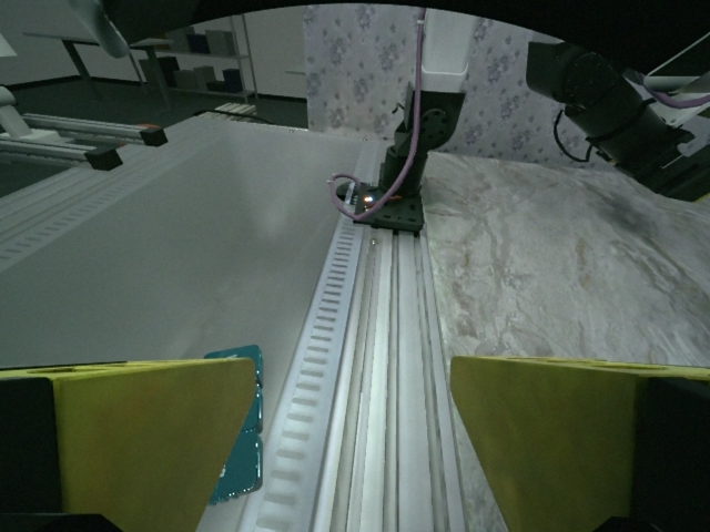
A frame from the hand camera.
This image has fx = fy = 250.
> Relative to the gripper, where exactly is pixel (505, 208): left/right, above/below, ahead/behind?
[a] 25.5 cm right, then 11.0 cm up, then 34.7 cm forward [b] 25.5 cm right, then 11.0 cm down, then 34.7 cm forward [c] 25.5 cm left, then 11.0 cm up, then 34.7 cm forward [d] 25.5 cm left, then 11.0 cm down, then 34.7 cm forward
[a] 25.5 cm right, then 11.0 cm up, then 34.7 cm forward
> How far is pixel (577, 52) from the end effector fingertips?
[a] 27.8 cm [b] 39.6 cm
[b] 39.6 cm
> Say how far the tool tip is from pixel (696, 357).
[a] 6.6 cm [b] 11.6 cm [c] 20.5 cm [d] 36.3 cm
[d] 36.3 cm
